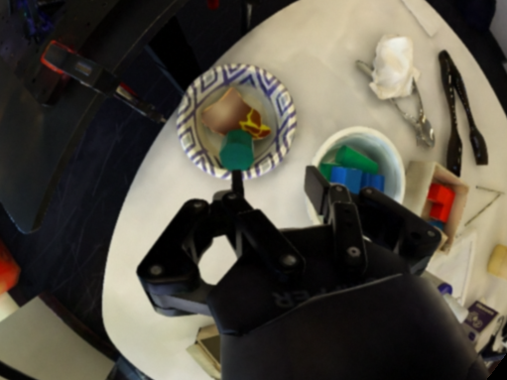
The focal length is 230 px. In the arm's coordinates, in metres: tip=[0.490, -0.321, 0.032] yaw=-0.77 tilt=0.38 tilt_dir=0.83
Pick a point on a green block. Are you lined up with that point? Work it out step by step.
Green block: pixel (229, 155)
Spot straight below the gripper: (258, 169)
Gap right in the image: about -0.034 m
Gap up in the image: about 0.019 m
Image right, in the arm's axes = (cos(yaw), sin(yaw)) = (cos(-0.77), sin(-0.77)) = (0.718, -0.696)
Image up, in the arm's axes = (-sin(yaw), cos(yaw)) = (0.696, 0.718)
Move = gap right * image right + gap up * image up = -0.034 * (0.718, -0.696) + 0.019 * (0.696, 0.718) = (-0.011, 0.037) m
Target = tip + move = (0.490, -0.321) + (-0.011, 0.037) = (0.479, -0.284) m
Length of the move = sqrt((-0.011)^2 + 0.037^2) = 0.039 m
Lined up (within 0.02 m)? 0.039 >= 0.02, so no
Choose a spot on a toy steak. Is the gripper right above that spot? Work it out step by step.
Toy steak: pixel (228, 104)
Spot straight below the gripper: (258, 169)
Gap right in the image: about -0.032 m
Gap up in the image: about 0.086 m
Image right, in the arm's axes = (cos(yaw), sin(yaw)) = (cos(-0.77), sin(-0.77)) = (0.718, -0.696)
Image up, in the arm's axes = (-sin(yaw), cos(yaw)) = (0.696, 0.718)
Move = gap right * image right + gap up * image up = -0.032 * (0.718, -0.696) + 0.086 * (0.696, 0.718) = (0.037, 0.084) m
Target = tip + move = (0.490, -0.321) + (0.037, 0.084) = (0.527, -0.237) m
Length of the move = sqrt(0.037^2 + 0.084^2) = 0.092 m
Lined up (within 0.02 m)? 0.092 >= 0.02, so no
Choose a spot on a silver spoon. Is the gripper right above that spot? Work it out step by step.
Silver spoon: pixel (427, 134)
Spot straight below the gripper: (258, 169)
Gap right in the image: about 0.323 m
Gap up in the image: about 0.043 m
Image right, in the arm's axes = (cos(yaw), sin(yaw)) = (cos(-0.77), sin(-0.77)) = (0.718, -0.696)
Image up, in the arm's axes = (-sin(yaw), cos(yaw)) = (0.696, 0.718)
Move = gap right * image right + gap up * image up = 0.323 * (0.718, -0.696) + 0.043 * (0.696, 0.718) = (0.262, -0.194) m
Target = tip + move = (0.490, -0.321) + (0.262, -0.194) = (0.752, -0.515) m
Length of the move = sqrt(0.262^2 + (-0.194)^2) = 0.326 m
Lined up (within 0.02 m)? 0.326 >= 0.02, so no
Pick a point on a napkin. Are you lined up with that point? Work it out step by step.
Napkin: pixel (400, 54)
Spot straight below the gripper: (258, 169)
Gap right in the image: about 0.247 m
Gap up in the image: about 0.170 m
Image right, in the arm's axes = (cos(yaw), sin(yaw)) = (cos(-0.77), sin(-0.77)) = (0.718, -0.696)
Image up, in the arm's axes = (-sin(yaw), cos(yaw)) = (0.696, 0.718)
Move = gap right * image right + gap up * image up = 0.247 * (0.718, -0.696) + 0.170 * (0.696, 0.718) = (0.296, -0.050) m
Target = tip + move = (0.490, -0.321) + (0.296, -0.050) = (0.786, -0.371) m
Length of the move = sqrt(0.296^2 + (-0.050)^2) = 0.300 m
Lined up (within 0.02 m)? 0.300 >= 0.02, so no
